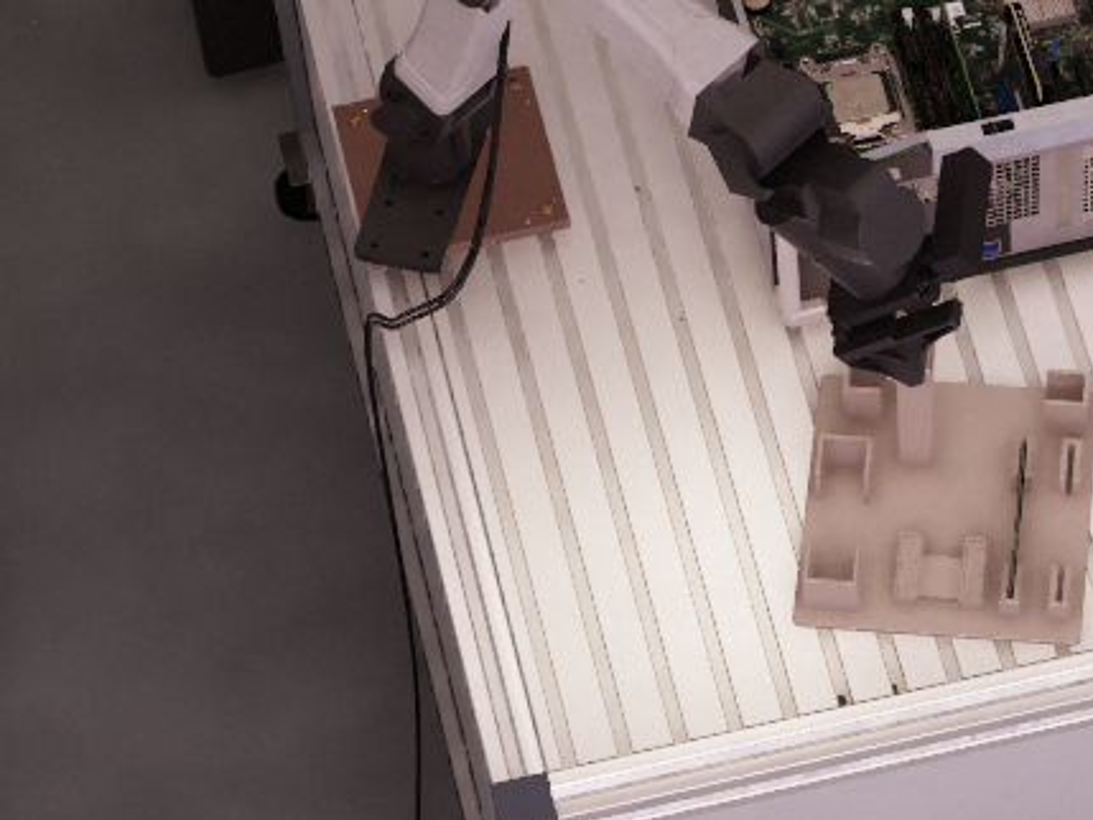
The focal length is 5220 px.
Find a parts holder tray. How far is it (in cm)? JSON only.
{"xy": [895, 543], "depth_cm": 377.3}
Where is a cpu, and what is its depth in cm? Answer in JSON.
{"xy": [864, 100], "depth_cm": 395.9}
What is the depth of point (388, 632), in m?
4.713
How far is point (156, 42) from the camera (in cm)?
510.9
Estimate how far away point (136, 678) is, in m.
4.693
